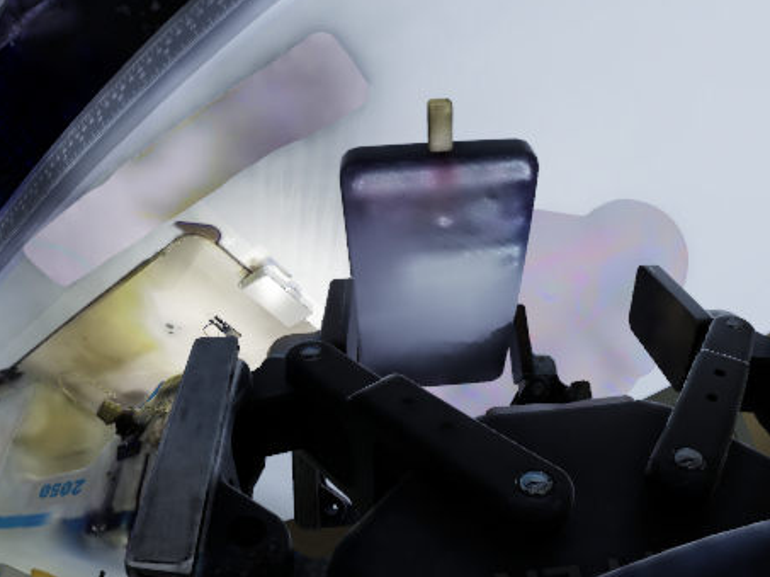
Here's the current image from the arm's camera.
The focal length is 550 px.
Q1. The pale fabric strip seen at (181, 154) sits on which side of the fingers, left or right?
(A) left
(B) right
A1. A

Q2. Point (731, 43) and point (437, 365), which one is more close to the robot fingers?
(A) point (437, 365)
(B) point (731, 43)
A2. A

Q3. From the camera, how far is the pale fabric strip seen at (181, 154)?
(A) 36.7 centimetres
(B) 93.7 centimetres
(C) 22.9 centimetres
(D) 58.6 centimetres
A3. A

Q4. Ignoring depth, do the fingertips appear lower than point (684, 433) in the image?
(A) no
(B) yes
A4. A

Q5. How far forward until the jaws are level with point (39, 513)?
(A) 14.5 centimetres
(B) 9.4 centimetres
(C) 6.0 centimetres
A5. B

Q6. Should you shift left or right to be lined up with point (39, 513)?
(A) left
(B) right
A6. A

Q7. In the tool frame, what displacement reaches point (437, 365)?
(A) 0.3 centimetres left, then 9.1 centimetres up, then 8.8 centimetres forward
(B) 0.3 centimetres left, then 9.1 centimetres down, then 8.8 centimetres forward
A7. B

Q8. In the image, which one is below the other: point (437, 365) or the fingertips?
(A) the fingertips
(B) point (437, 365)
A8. B

